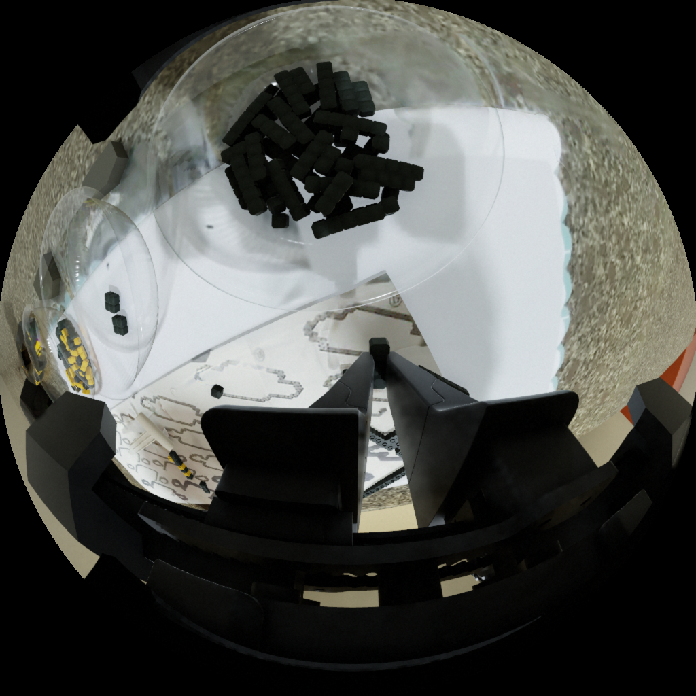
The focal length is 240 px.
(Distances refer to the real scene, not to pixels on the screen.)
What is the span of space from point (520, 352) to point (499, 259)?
0.081 m

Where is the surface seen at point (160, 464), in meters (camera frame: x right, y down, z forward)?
(-0.263, 0.164, 0.240)

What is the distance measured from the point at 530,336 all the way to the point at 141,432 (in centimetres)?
42.5

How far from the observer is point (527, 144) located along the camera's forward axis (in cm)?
9.0

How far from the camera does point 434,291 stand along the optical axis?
0.143 m

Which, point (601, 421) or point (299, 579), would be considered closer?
point (299, 579)

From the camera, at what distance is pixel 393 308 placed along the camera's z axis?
146mm

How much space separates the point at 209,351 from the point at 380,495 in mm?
244

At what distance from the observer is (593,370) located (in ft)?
0.578

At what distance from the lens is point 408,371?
0.267 ft

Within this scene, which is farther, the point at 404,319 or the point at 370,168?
the point at 404,319

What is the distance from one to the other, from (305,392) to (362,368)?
9.9cm

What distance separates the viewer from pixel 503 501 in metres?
0.029

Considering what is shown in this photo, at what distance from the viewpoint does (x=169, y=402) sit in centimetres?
18.3

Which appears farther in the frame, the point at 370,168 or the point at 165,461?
the point at 165,461

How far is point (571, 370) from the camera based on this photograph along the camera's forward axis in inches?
6.88

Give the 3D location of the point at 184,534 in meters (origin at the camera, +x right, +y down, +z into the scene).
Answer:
(-0.026, 0.030, 0.024)
